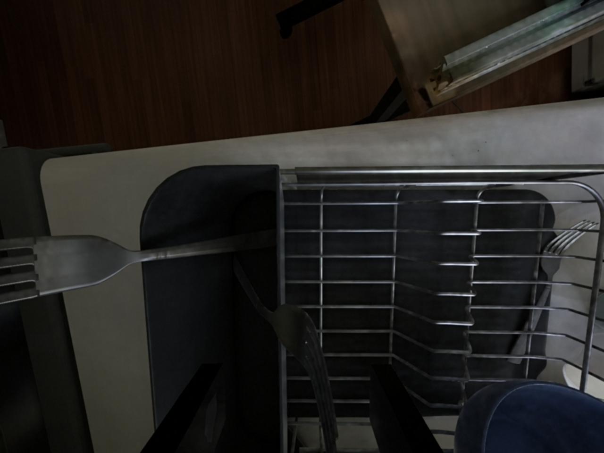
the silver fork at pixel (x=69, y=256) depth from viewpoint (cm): 8.3
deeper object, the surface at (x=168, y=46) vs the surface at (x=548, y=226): surface at (x=168, y=46)
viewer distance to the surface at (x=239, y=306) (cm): 21.0
